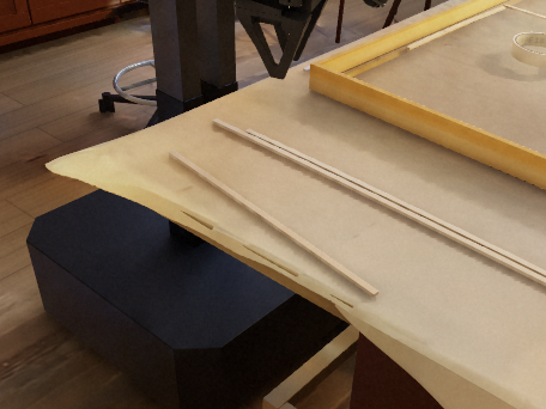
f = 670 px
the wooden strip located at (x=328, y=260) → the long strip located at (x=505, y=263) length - 0.14 m
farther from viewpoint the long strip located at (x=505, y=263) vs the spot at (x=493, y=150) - the spot at (x=493, y=150)
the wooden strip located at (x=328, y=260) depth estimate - 0.52 m
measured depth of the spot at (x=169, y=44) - 1.28 m
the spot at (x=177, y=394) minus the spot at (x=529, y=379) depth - 0.91 m
